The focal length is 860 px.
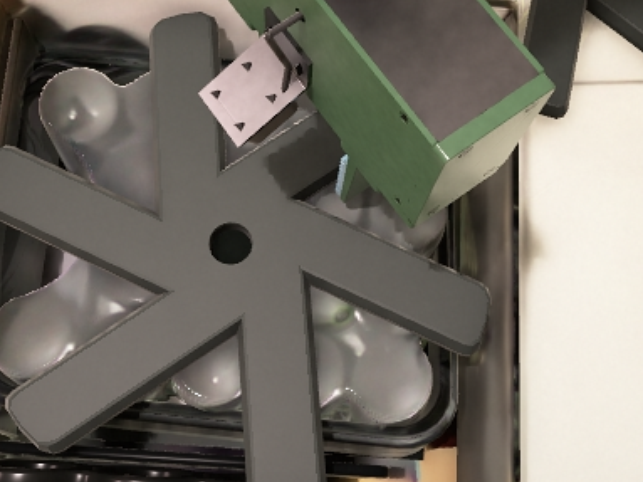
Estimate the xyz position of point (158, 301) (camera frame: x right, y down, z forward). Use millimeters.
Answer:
(-76, 28, 401)

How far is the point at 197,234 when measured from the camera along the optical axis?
41.0 cm

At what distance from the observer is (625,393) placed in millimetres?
497

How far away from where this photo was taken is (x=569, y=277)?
519 millimetres

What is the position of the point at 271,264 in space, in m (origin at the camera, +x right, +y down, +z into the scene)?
(-0.024, 0.011, 0.408)

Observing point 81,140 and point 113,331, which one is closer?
point 113,331

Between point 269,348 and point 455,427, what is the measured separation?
144mm

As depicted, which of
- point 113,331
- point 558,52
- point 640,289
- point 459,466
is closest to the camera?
point 113,331

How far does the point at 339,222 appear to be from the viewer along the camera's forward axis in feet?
1.361

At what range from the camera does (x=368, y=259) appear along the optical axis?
0.410 m

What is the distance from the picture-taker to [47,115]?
43.6 cm

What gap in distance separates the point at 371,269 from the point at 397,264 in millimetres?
12

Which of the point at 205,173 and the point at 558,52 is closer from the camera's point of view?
the point at 205,173

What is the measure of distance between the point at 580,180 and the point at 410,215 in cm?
26.8

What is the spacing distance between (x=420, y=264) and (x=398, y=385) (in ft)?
0.190

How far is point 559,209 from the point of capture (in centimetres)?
53.4

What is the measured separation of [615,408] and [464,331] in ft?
0.481

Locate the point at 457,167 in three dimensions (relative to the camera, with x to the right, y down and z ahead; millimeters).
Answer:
(42, -23, 267)

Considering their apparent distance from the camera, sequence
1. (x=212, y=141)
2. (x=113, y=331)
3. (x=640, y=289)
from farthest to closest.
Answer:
(x=640, y=289), (x=212, y=141), (x=113, y=331)

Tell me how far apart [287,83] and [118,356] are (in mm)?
158

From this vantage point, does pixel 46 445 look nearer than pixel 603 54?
Yes

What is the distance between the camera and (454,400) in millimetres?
428

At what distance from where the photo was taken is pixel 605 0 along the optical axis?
1.864 feet
